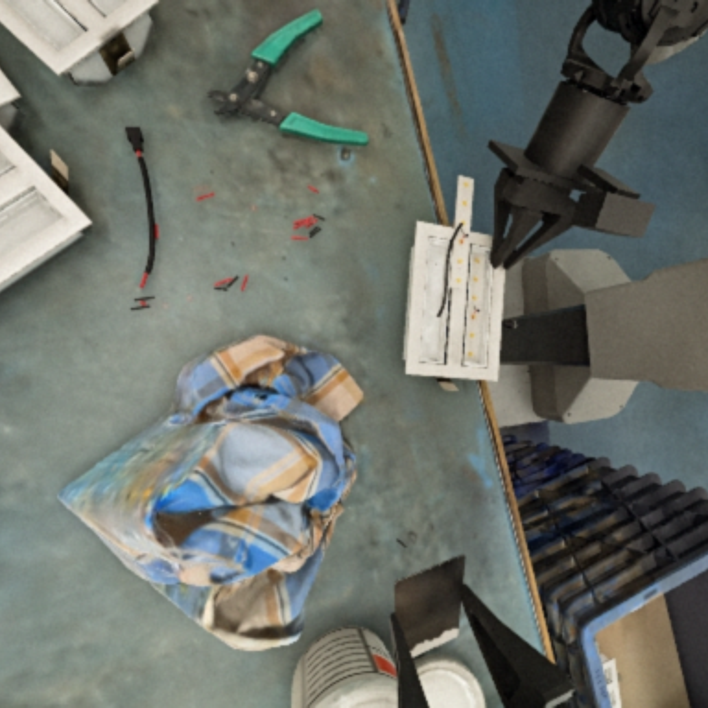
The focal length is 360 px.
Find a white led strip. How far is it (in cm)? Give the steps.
Position in the image: (461, 253)
Opposite edges: (457, 289), (466, 177)
Size in the image = √((466 − 457)² + (289 − 177)²) = 112 px
Actual size ≈ 11.7 cm
Distance = focal length × actual size / size in the image = 360 × 11.7 / 112 = 37.6 cm
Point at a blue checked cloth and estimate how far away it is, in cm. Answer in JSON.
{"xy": [283, 474], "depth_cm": 25.2}
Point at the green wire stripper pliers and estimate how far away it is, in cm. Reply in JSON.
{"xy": [236, 102], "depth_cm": 34.6}
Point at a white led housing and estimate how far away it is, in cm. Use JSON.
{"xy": [478, 356], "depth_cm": 39.0}
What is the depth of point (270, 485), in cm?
24.8
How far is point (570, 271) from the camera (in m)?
0.960
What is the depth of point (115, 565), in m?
0.322
